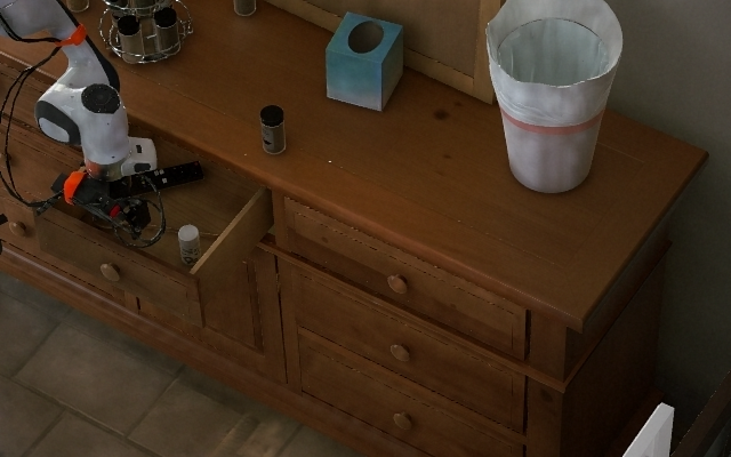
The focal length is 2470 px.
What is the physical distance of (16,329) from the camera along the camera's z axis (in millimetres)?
5485

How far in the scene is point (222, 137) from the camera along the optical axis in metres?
4.654

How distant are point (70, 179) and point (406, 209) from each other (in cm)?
61.6

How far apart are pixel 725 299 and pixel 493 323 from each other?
595mm

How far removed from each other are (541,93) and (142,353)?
1.494 metres

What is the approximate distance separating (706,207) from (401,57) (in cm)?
65.9

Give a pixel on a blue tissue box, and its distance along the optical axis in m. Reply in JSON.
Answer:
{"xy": [366, 77], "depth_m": 4.633}

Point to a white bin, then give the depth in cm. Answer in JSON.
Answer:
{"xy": [546, 62], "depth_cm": 450.7}

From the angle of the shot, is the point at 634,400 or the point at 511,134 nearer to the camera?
the point at 511,134

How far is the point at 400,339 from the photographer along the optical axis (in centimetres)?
480.0

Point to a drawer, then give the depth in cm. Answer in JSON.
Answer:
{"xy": [331, 387], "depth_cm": 507.4}

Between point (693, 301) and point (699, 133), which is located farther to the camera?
point (693, 301)

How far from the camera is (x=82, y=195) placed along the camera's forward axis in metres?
4.494

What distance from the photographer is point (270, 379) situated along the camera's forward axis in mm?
5203

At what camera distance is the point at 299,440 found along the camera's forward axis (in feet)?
17.268

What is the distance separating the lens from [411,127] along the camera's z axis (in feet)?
15.282

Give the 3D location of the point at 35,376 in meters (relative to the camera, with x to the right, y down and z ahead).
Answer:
(-0.720, 0.323, 5.397)

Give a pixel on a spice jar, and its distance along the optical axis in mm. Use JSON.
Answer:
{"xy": [270, 143], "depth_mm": 4597}

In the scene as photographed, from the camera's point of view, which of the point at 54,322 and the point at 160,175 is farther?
the point at 54,322

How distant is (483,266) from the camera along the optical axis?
14.524 feet

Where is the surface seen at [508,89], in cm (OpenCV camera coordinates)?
(25.0, -24.2, 431.2)
